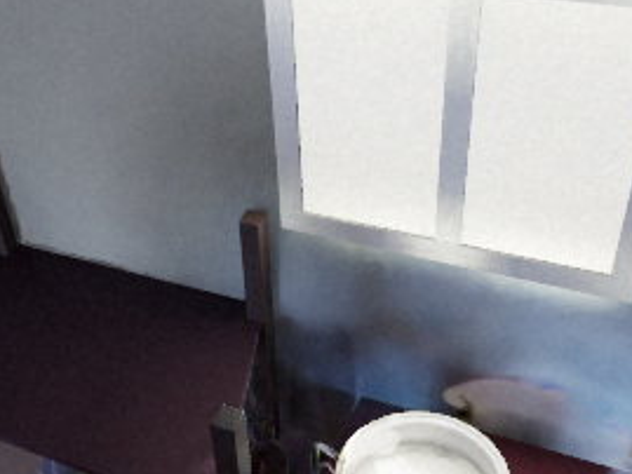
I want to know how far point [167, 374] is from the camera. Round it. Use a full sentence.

The distance between the lens and point [167, 374] is 158 centimeters.

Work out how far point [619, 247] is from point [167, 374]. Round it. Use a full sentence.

A straight line from point [619, 247] to point [167, 374] would be 76 centimeters long.

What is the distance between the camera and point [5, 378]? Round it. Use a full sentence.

The camera is separated from point [5, 378] by 158 centimeters.

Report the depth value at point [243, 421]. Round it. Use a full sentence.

From the viewpoint of this photo, point [243, 421] is 121 centimeters away.

